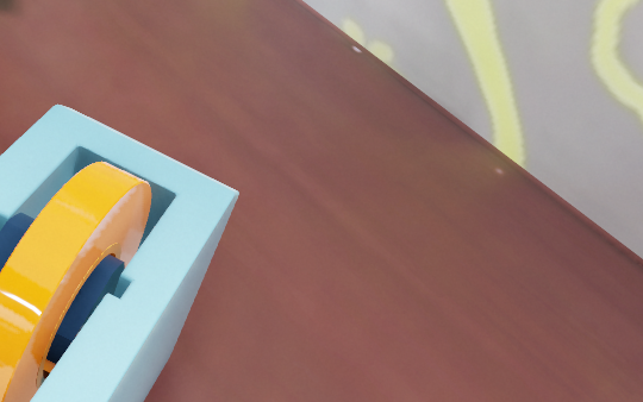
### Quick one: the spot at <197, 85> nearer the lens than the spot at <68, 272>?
Nope.

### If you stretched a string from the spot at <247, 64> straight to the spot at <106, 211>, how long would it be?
9.0 inches.

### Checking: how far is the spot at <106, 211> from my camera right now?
5.1 inches.

